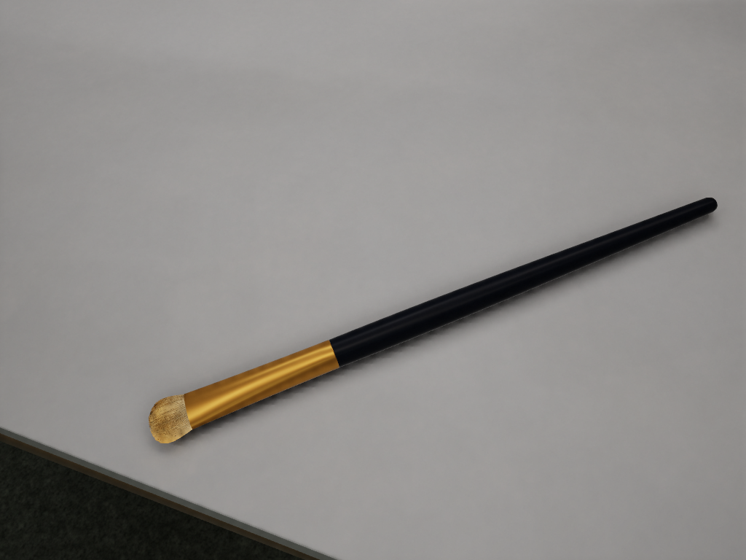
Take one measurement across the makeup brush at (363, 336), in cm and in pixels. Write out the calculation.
Real size ≈ 12.0 cm
Opposite edges: (149, 427), (604, 234)
Size in pixels = √((604 − 149)² + (427 − 234)²) = 494 px
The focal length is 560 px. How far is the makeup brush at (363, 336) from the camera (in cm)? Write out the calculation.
Distance from the camera = focal length × real size ÷ size in pixels = 560 × 12.0 ÷ 494 = 13.6 cm
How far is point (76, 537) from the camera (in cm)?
73.2
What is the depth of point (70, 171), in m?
0.18
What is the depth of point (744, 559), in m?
0.11
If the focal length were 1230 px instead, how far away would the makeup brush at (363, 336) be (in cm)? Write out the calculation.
Distance from the camera = focal length × real size ÷ size in pixels = 1230 × 12.0 ÷ 494 = 29.9 cm
